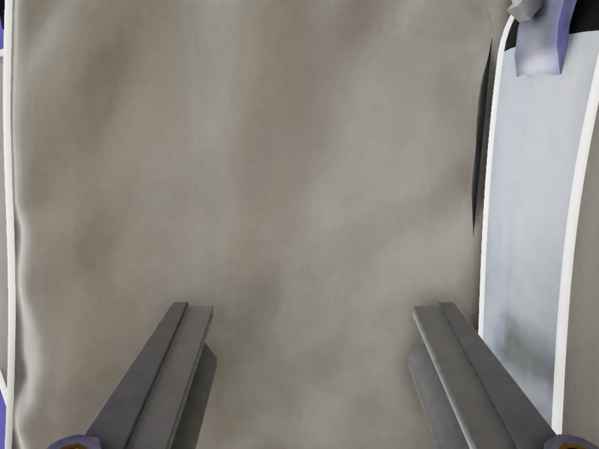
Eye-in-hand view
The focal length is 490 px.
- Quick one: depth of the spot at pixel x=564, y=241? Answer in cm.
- 13.6 centimeters
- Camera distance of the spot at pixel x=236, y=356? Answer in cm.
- 18.1 centimeters
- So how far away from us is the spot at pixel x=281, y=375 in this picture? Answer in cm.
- 18.2 centimeters
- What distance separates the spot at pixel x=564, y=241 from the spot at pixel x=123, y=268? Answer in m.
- 0.142 meters
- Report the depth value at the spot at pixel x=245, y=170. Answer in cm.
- 17.2 centimeters
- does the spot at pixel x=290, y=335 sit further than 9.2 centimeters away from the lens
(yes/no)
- yes
